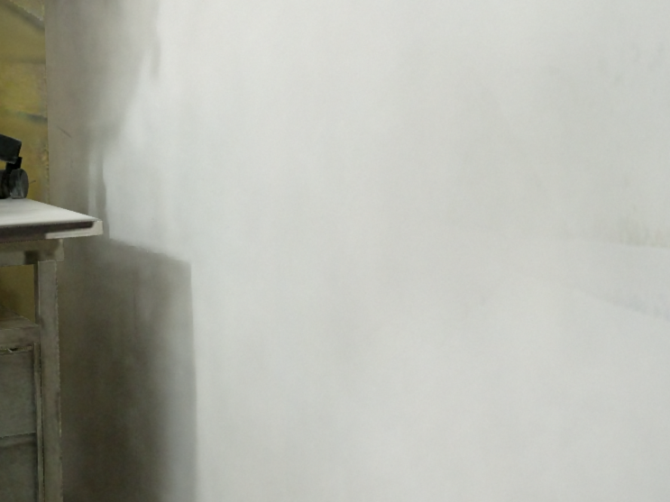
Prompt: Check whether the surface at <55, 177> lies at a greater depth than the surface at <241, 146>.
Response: yes

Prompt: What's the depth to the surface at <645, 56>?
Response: 0.92 m

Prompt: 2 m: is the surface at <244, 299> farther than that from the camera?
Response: no

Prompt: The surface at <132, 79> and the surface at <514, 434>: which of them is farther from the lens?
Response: the surface at <132, 79>

